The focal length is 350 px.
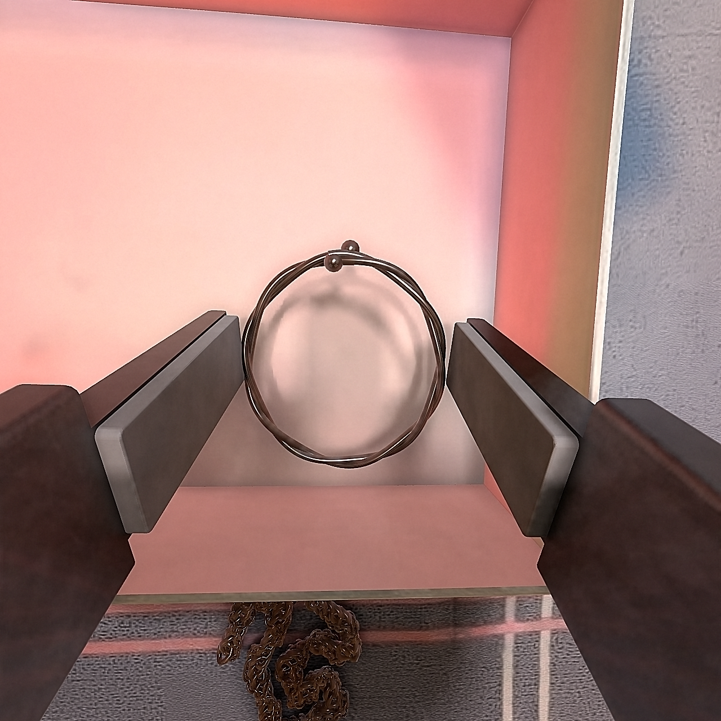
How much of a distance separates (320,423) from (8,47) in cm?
14.4

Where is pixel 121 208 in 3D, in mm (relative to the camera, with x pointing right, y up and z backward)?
(-73, 47, -108)

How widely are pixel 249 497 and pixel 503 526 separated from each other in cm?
7.6

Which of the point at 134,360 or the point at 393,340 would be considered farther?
the point at 393,340

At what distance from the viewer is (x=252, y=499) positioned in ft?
0.357

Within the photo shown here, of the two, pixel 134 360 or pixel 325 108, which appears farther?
pixel 325 108

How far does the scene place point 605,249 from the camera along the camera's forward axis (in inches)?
2.70

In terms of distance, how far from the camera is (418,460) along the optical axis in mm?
121

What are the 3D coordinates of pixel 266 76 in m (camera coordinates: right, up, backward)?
(-0.029, 0.086, -0.107)

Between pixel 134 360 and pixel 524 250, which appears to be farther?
pixel 524 250

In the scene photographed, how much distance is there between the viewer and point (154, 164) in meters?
0.107

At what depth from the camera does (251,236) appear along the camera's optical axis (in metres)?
0.111

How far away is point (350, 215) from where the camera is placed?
4.43 inches

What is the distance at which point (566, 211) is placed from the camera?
0.080 metres

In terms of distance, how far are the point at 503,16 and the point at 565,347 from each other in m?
0.101

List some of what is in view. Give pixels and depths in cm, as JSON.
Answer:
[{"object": "twisted bangle", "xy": [348, 462], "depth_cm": 9.6}]

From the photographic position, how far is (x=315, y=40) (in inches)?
4.21
